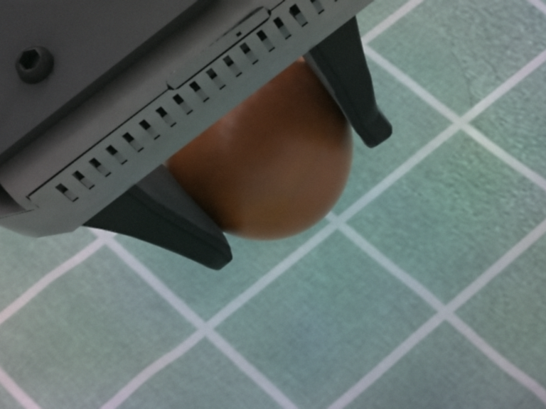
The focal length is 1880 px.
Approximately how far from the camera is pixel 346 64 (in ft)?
1.22

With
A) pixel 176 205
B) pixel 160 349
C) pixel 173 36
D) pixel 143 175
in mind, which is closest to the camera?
pixel 173 36

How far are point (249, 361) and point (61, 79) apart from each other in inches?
8.69

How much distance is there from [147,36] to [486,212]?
25.0 cm

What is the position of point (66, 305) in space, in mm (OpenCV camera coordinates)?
(-53, 26, 482)

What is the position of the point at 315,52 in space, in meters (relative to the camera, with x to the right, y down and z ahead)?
(0.008, -0.030, 0.365)

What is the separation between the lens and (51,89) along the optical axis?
0.26 m

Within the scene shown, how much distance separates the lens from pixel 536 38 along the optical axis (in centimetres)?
53.2

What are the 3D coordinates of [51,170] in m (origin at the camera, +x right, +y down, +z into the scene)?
(-0.031, -0.005, 0.264)

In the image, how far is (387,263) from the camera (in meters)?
0.49

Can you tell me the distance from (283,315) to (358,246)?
0.03 meters

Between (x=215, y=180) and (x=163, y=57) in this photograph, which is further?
(x=215, y=180)

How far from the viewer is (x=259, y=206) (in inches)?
15.33

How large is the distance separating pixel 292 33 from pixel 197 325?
0.710 feet

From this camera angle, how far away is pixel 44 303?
19.02 inches

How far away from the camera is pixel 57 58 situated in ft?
0.86

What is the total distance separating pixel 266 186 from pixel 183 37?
12.8 centimetres

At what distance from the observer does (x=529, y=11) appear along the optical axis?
53.8cm

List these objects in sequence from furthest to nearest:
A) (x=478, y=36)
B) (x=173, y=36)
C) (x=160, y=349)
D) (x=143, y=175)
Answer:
(x=478, y=36) > (x=160, y=349) > (x=143, y=175) > (x=173, y=36)

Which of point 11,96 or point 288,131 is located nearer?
point 11,96

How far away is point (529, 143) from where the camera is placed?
510 millimetres

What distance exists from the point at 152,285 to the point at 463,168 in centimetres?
9.0

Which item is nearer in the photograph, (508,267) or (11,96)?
(11,96)
